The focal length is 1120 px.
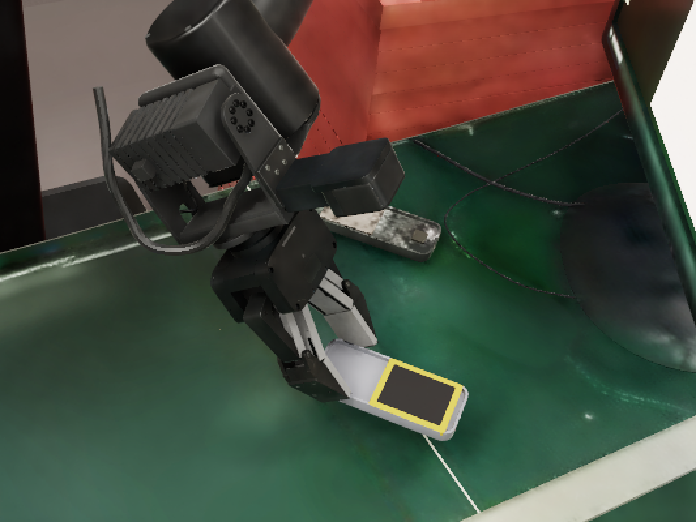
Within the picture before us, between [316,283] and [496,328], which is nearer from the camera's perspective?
[316,283]

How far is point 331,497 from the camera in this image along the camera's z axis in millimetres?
828

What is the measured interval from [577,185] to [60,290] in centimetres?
51.1

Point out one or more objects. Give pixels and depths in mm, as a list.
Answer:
- yellow framed handset (396, 397): 834 mm

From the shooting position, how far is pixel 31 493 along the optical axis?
2.629 ft

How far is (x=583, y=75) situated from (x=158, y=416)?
2.272 ft

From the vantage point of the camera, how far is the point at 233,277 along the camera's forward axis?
77.2 centimetres

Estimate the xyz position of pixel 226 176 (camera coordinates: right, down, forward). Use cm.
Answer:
(-8.8, -6.1, 81.4)

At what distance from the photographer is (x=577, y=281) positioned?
101.5cm

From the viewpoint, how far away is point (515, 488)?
85.2 centimetres

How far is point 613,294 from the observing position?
100.2 cm

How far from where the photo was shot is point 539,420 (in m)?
0.901

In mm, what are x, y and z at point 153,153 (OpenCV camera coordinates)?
(-128, -71, 742)

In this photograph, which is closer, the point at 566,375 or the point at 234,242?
the point at 234,242

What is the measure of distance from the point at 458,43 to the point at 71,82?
136.7 cm

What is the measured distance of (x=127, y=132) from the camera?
2.480ft

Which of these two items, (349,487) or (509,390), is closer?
(349,487)

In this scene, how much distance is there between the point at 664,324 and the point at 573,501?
0.214 m
